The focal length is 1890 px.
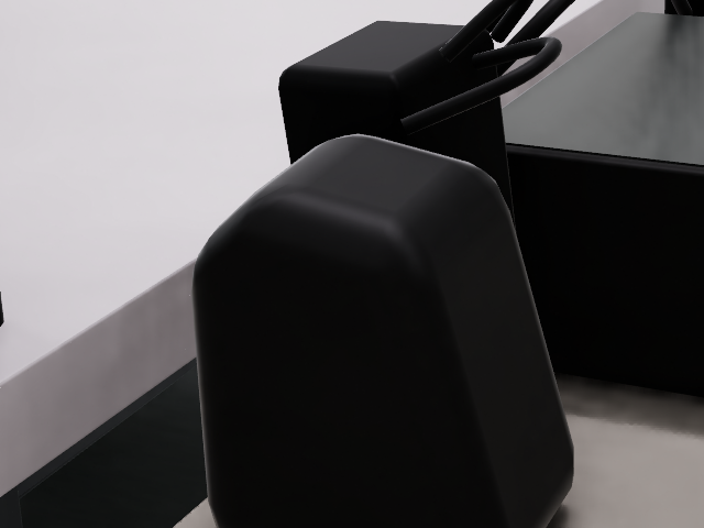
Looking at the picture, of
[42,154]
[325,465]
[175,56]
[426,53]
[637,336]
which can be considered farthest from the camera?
[175,56]

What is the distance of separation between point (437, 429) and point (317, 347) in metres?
0.027

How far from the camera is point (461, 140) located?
41.8 cm

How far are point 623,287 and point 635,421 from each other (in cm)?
3.2

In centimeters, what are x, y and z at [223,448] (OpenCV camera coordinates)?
(-2.5, 3.7, 37.5)

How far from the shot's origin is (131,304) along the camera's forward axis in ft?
1.417

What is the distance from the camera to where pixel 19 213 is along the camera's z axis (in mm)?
488

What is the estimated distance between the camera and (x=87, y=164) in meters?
0.523

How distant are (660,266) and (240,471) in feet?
0.403

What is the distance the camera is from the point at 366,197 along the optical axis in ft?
1.177

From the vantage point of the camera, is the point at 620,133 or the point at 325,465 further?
the point at 620,133

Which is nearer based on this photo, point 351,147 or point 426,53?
point 351,147

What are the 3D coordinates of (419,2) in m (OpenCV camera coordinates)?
(0.024, -0.094, 0.676)

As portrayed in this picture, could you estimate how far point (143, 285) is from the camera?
439 millimetres

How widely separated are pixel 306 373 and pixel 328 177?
3.8 cm

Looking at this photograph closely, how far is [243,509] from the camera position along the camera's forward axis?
379 millimetres

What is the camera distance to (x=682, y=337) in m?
0.446
